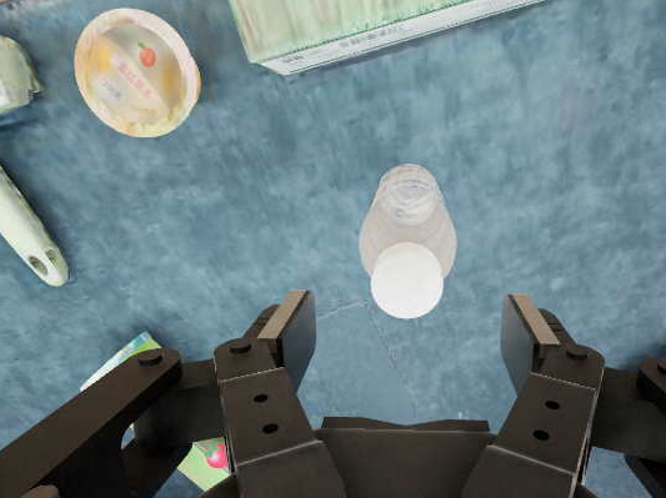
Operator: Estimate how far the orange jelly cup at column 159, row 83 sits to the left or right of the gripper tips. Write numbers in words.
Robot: one hundred ninety millimetres to the left
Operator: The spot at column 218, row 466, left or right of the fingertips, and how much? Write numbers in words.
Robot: one hundred seventy-seven millimetres to the left
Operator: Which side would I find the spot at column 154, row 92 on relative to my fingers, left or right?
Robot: left
